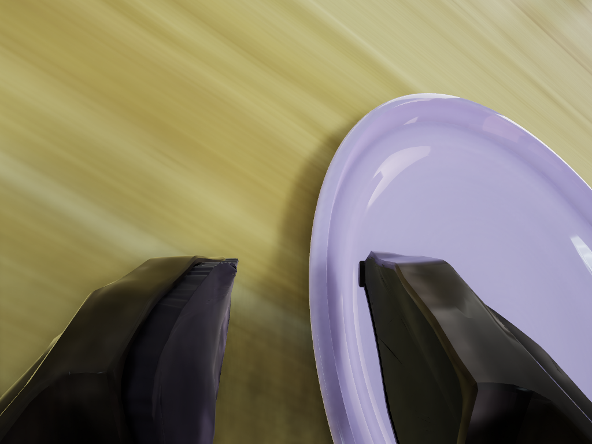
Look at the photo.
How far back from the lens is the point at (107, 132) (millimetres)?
Around 101 millimetres.

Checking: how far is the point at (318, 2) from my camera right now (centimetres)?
Around 18.1 centimetres.

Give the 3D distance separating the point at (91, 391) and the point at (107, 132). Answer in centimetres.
Around 8.6 centimetres.

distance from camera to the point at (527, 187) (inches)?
Around 7.2 inches.

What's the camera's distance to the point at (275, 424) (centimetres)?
Around 9.0 centimetres.

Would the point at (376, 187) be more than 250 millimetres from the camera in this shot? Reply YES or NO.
NO.

